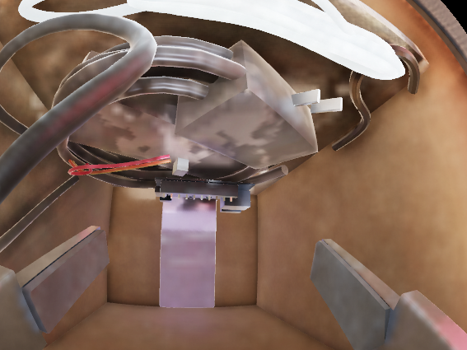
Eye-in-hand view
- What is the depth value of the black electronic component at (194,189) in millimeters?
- About 140 mm
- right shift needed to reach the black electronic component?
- No
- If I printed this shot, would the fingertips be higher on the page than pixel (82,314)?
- Yes
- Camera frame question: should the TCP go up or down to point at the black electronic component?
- Up
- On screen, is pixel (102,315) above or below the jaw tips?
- Below
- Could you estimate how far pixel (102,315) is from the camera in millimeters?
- About 195 mm
